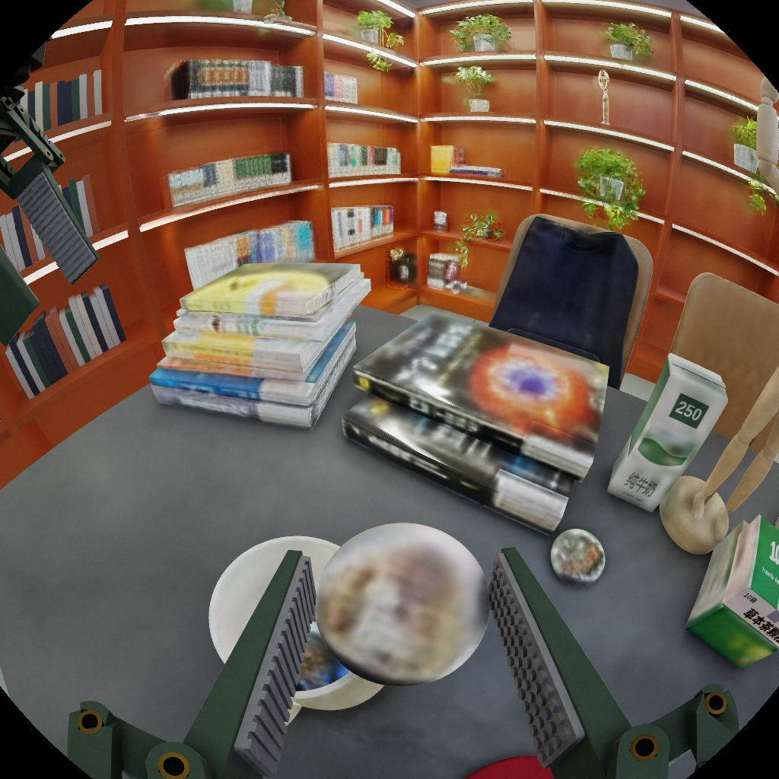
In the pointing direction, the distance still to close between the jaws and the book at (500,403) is 7 inches.
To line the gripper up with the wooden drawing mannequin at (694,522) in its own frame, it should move 10 inches right and 3 inches down.
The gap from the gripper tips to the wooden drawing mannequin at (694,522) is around 11 inches.
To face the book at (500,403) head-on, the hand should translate 4 inches right and 1 inch up.
